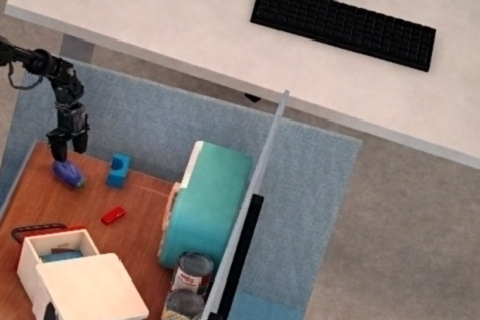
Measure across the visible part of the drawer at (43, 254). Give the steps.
Actual size ≈ 14.2 cm
Endpoints: (15, 270), (87, 230)
Size in pixels = sqrt((87 - 15)^2 + (270 - 230)^2) = 82 px
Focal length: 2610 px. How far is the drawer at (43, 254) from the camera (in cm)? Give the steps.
Distance = focal length * actual size / size in pixels = 2610 * 14.2 / 82 = 452.0 cm
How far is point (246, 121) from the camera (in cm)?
472.7
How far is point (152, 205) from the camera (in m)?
4.696
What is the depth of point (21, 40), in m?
6.041
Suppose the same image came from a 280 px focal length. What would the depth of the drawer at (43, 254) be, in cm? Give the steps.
Distance = focal length * actual size / size in pixels = 280 * 14.2 / 82 = 48.5 cm
